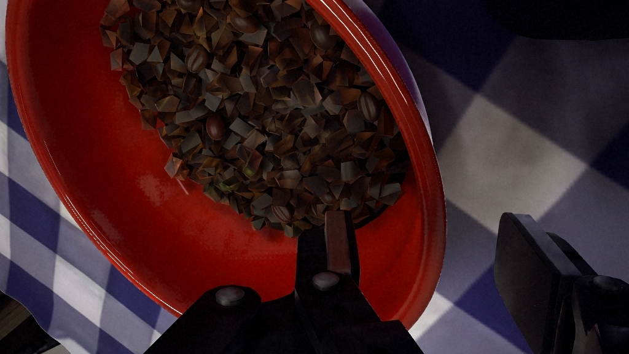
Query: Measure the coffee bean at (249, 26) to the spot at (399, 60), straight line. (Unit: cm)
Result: Approx. 5.6 cm
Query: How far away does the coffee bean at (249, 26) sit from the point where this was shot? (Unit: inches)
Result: Approx. 7.9 in
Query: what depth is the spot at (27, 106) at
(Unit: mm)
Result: Approx. 229 mm
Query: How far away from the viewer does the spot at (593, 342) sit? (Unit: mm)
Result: Approx. 102 mm
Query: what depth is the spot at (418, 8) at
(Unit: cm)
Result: Approx. 19.6 cm
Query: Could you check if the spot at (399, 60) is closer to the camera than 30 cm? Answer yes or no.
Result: Yes
